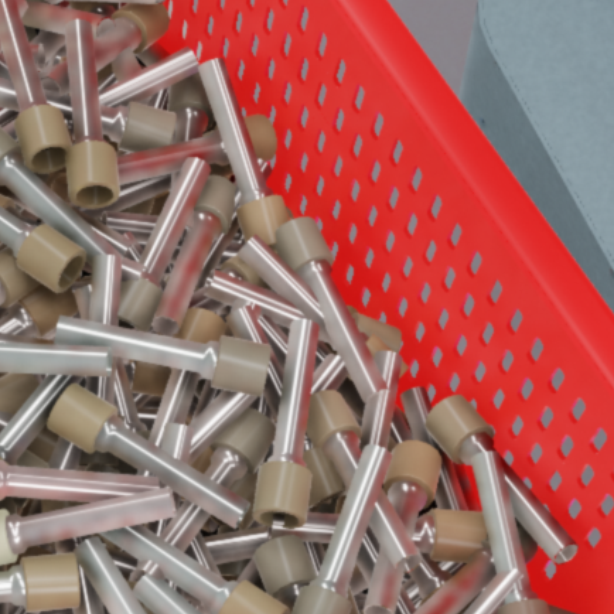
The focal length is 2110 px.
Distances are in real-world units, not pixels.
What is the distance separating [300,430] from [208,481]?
0.139 ft

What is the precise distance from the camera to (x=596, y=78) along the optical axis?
1.39m

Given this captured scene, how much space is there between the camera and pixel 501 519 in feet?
2.77

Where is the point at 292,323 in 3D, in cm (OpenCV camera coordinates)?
(-0.6, 0.7, 87.0)

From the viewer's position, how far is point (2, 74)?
94.6cm

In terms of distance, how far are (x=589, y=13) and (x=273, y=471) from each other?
0.67m

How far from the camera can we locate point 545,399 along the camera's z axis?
82.5cm

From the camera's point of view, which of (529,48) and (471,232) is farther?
(529,48)

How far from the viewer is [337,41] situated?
2.800ft

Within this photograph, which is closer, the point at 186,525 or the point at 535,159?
the point at 186,525

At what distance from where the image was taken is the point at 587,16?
141.3 cm

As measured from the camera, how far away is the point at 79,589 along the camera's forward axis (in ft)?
2.66

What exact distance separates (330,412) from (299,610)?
0.09 meters

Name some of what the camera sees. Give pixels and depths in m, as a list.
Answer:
- silver tube (4, 543): 0.813 m

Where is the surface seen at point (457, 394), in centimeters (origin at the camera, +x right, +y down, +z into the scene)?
(6.3, 3.7, 89.2)

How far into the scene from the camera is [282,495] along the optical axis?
826 millimetres

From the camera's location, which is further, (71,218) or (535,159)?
(535,159)

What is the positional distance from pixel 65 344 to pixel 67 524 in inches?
3.03
